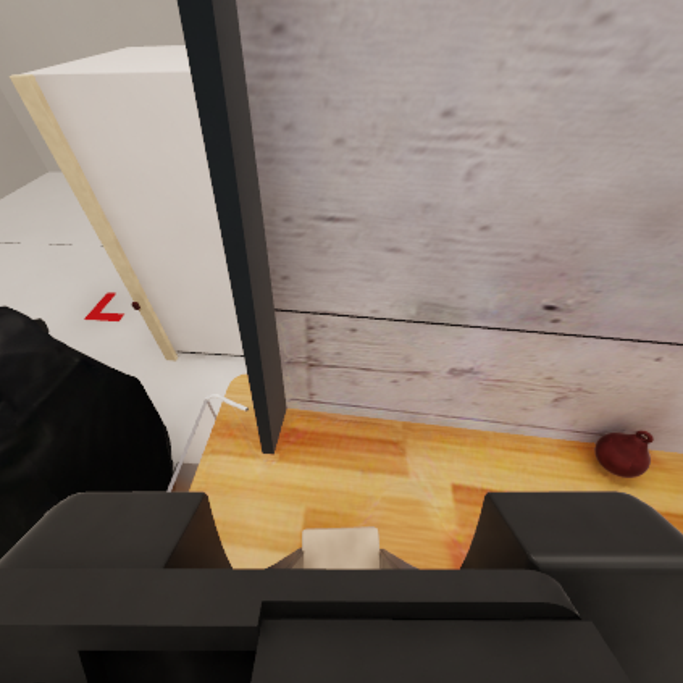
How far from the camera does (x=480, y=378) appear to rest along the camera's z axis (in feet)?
0.85

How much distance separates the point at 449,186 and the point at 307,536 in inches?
6.33

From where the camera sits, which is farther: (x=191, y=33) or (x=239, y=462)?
(x=239, y=462)

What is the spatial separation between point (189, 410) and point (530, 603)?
4.209 ft

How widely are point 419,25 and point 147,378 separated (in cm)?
139.6

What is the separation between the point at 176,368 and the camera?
4.250ft

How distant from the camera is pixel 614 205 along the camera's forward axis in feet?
0.52

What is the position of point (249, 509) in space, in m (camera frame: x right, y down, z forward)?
(-0.071, 0.123, 0.265)

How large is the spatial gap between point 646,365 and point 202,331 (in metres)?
1.20

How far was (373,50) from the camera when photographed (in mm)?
123

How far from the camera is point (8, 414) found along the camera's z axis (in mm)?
635

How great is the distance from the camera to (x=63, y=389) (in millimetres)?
715

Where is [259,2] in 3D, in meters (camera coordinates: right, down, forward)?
(-0.031, -0.124, 0.115)

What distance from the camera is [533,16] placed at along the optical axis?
0.11 meters

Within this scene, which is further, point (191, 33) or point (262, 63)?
point (262, 63)

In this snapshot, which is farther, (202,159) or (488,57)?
(202,159)

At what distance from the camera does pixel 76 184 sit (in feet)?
2.64

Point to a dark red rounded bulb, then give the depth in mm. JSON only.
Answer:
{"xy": [614, 454], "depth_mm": 270}
